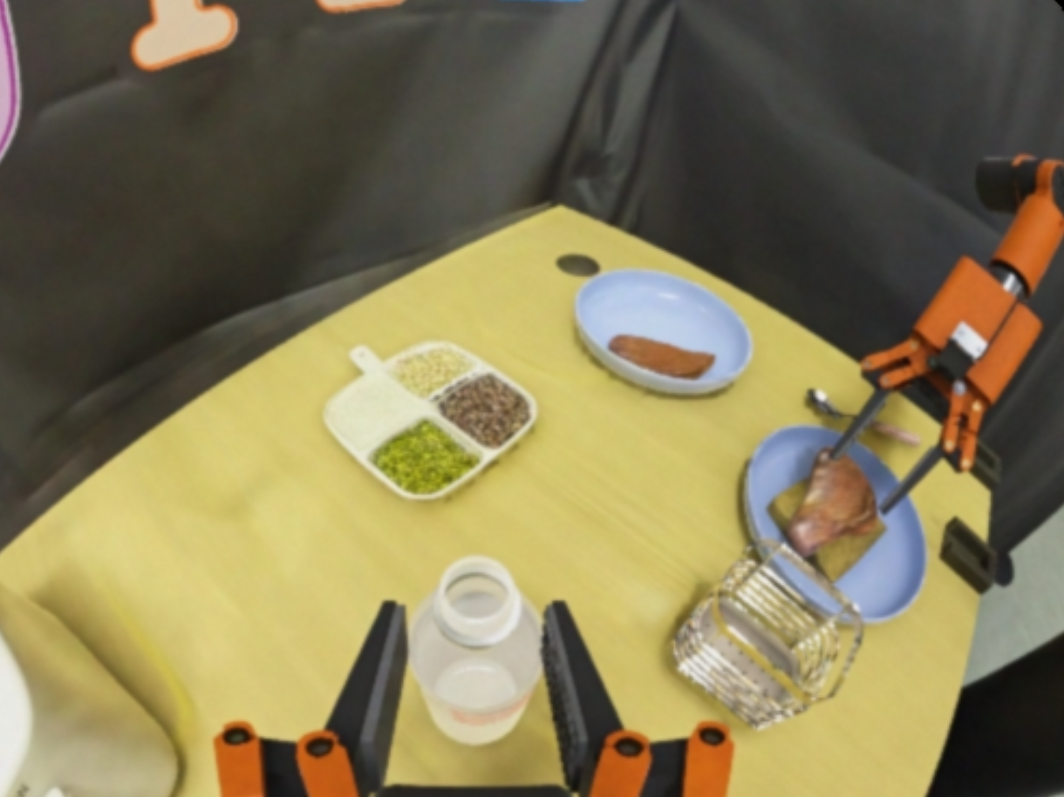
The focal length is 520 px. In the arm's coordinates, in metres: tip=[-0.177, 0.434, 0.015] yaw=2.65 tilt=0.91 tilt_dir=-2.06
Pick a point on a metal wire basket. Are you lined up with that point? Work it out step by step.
Metal wire basket: pixel (724, 646)
Going straight down, the gripper lands at: (474, 638)
Error right in the picture ~ 0.185 m
Error up in the picture ~ 0.041 m
Picture right, in the arm's axes = (cos(yaw), sin(yaw)) = (cos(2.65), sin(2.65)) = (-0.882, 0.472)
Picture up, in the arm's axes = (-sin(yaw), cos(yaw)) = (-0.472, -0.882)
Move = error right * picture right + error up * picture up = 0.185 * (-0.882, 0.472) + 0.041 * (-0.472, -0.882) = (-0.183, 0.051) m
New position = tip + move = (-0.177, 0.434) + (-0.183, 0.051) = (-0.360, 0.485) m
Distance to move = sqrt((-0.183)**2 + 0.051**2) = 0.190 m
Lined up (within 0.02 m)? 0.190 >= 0.02, so no
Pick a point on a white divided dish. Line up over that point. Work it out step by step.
White divided dish: pixel (430, 407)
Going straight down, the gripper lands at: (474, 638)
Error right in the picture ~ -0.042 m
Error up in the picture ~ 0.270 m
Picture right, in the arm's axes = (cos(yaw), sin(yaw)) = (cos(2.65), sin(2.65)) = (-0.882, 0.472)
Picture up, in the arm's axes = (-sin(yaw), cos(yaw)) = (-0.472, -0.882)
Move = error right * picture right + error up * picture up = -0.042 * (-0.882, 0.472) + 0.270 * (-0.472, -0.882) = (-0.090, -0.258) m
New position = tip + move = (-0.177, 0.434) + (-0.090, -0.258) = (-0.267, 0.176) m
Distance to move = sqrt((-0.090)**2 + (-0.258)**2) = 0.273 m
Lined up already (within 0.02 m)? 0.273 >= 0.02, so no
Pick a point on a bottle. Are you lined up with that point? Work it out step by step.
Bottle: pixel (482, 610)
Going straight down, the gripper lands at: (474, 638)
Error right in the picture ~ 0.004 m
Error up in the picture ~ 0.042 m
Picture right, in the arm's axes = (cos(yaw), sin(yaw)) = (cos(2.65), sin(2.65)) = (-0.882, 0.472)
Picture up, in the arm's axes = (-sin(yaw), cos(yaw)) = (-0.472, -0.882)
Move = error right * picture right + error up * picture up = 0.004 * (-0.882, 0.472) + 0.042 * (-0.472, -0.882) = (-0.023, -0.035) m
New position = tip + move = (-0.177, 0.434) + (-0.023, -0.035) = (-0.200, 0.399) m
Distance to move = sqrt((-0.023)**2 + (-0.035)**2) = 0.042 m
Lined up (within 0.02 m)? 0.042 >= 0.02, so no
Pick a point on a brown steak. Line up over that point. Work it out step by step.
Brown steak: pixel (836, 517)
Going straight down, the gripper lands at: (474, 638)
Error right in the picture ~ 0.313 m
Error up in the picture ~ 0.134 m
Picture right, in the arm's axes = (cos(yaw), sin(yaw)) = (cos(2.65), sin(2.65)) = (-0.882, 0.472)
Picture up, in the arm's axes = (-sin(yaw), cos(yaw)) = (-0.472, -0.882)
Move = error right * picture right + error up * picture up = 0.313 * (-0.882, 0.472) + 0.134 * (-0.472, -0.882) = (-0.339, 0.030) m
New position = tip + move = (-0.177, 0.434) + (-0.339, 0.030) = (-0.516, 0.464) m
Distance to move = sqrt((-0.339)**2 + 0.030**2) = 0.340 m
Lined up already (within 0.02 m)? 0.340 >= 0.02, so no
